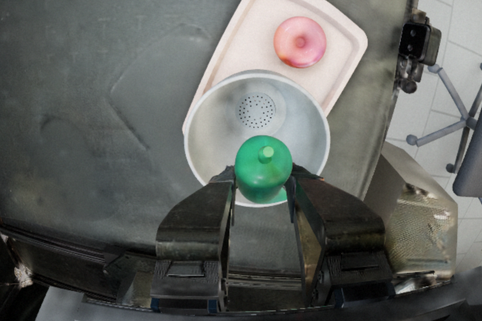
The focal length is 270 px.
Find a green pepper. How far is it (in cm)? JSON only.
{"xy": [266, 152], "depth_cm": 11.3}
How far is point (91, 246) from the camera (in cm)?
44.3
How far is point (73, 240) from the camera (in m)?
0.438
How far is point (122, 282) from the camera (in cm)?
41.5
